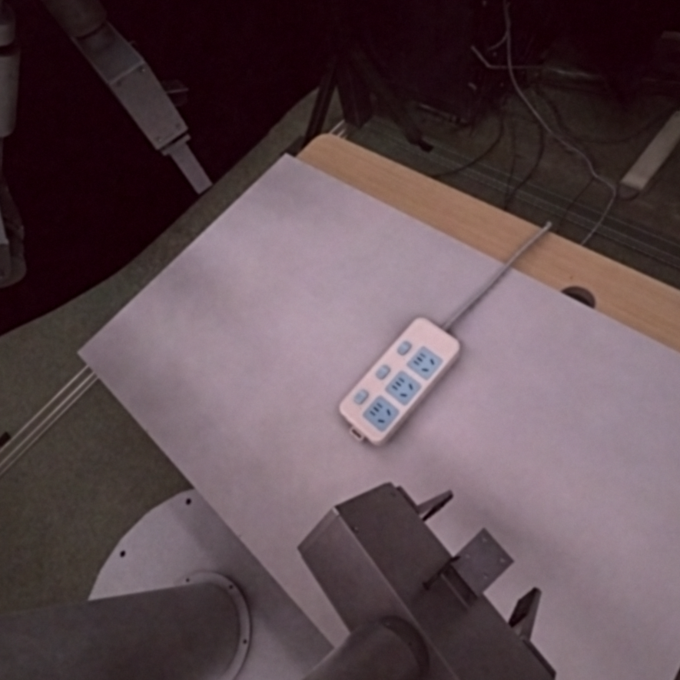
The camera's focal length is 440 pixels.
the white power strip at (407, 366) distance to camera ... 54.9 cm
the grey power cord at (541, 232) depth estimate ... 62.0 cm
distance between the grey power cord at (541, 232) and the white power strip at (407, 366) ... 28.4 cm
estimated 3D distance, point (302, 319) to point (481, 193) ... 106.4 cm
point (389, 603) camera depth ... 26.2 cm
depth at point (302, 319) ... 64.1 cm
